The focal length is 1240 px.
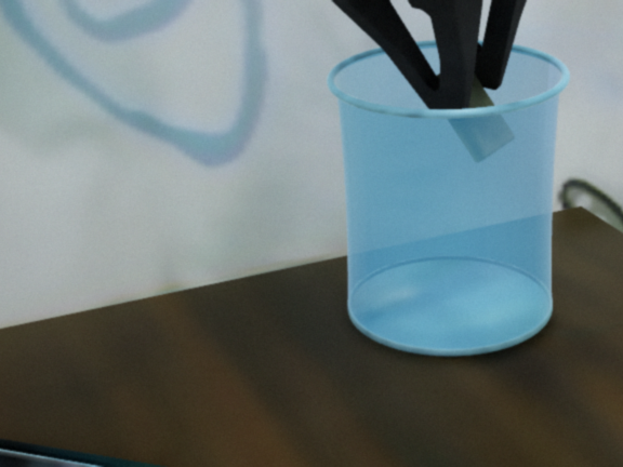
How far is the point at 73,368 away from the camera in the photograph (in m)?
0.462

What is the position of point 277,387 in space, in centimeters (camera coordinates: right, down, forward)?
(-1.2, 5.5, 44.2)

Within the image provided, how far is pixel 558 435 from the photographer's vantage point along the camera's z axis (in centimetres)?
40.7

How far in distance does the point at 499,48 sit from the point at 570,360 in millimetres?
117

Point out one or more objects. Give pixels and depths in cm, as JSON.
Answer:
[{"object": "blue pencil cup", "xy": [447, 259], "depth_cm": 44.0}]

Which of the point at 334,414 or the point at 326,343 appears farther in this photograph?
the point at 326,343

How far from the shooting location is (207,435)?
0.417m

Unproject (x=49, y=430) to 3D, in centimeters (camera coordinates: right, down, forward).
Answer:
(-8.9, 6.7, 42.4)

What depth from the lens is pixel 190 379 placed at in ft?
1.476

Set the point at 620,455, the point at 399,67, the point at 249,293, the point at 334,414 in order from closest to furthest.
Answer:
the point at 620,455 < the point at 334,414 < the point at 399,67 < the point at 249,293

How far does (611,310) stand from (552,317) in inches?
0.95

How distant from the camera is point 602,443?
15.79 inches

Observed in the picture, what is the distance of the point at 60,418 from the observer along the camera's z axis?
43.0 centimetres

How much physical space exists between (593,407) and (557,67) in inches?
4.93

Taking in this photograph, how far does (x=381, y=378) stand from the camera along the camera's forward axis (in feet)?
1.458

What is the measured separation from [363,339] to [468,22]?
0.131 meters

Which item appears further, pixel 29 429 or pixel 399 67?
pixel 399 67

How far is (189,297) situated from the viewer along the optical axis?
50.9cm
